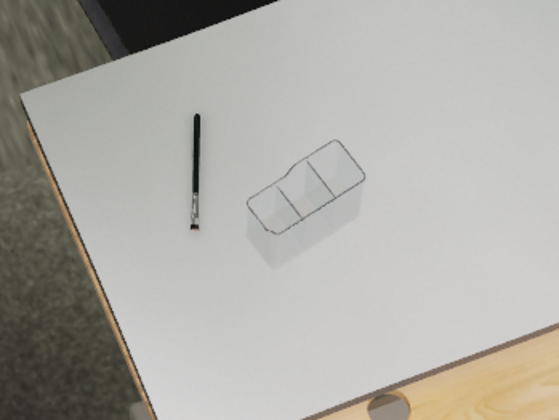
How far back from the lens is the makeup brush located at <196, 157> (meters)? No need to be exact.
4.5

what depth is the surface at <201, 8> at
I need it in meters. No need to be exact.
4.9

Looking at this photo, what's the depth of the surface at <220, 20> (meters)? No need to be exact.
4.9

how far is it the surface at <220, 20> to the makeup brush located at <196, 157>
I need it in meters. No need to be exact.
0.4

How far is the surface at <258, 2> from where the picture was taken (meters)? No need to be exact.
4.9

